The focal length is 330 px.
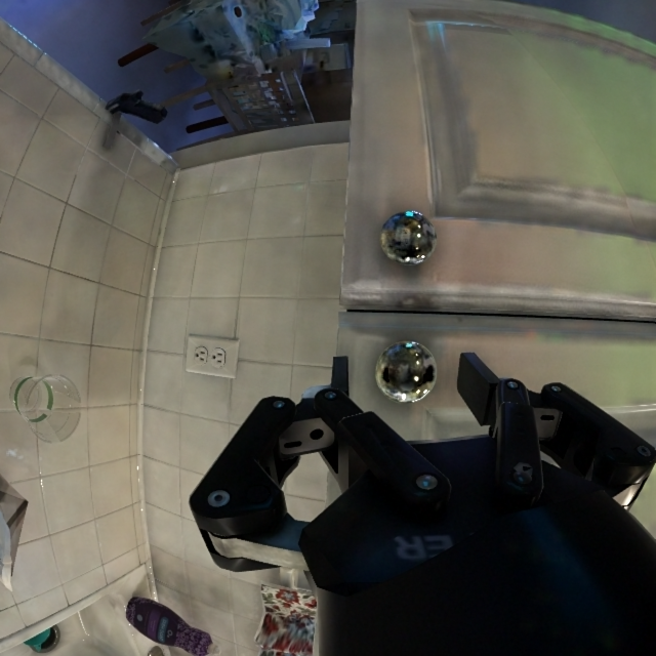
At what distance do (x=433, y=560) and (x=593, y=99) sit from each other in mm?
354

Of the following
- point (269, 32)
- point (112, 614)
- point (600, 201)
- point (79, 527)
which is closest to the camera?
point (600, 201)

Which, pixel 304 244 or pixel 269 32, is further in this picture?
pixel 269 32

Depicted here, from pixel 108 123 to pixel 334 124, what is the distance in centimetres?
44.9

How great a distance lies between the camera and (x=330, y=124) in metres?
0.584

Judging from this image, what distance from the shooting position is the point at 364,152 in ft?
0.713

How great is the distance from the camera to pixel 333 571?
0.053 m

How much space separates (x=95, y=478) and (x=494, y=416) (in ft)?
2.155

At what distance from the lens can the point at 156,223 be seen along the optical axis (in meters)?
0.628

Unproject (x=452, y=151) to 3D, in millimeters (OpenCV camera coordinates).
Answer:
(92, -130, 208)

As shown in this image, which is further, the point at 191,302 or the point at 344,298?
the point at 191,302

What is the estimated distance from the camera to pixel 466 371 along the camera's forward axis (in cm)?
15.0

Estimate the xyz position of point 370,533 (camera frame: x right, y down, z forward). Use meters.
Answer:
(0.009, 0.045, 0.062)

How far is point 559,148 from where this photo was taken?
0.183 m

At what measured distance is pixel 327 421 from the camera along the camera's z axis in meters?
0.107

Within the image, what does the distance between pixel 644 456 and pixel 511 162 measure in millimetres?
206

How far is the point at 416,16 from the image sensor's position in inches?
9.27

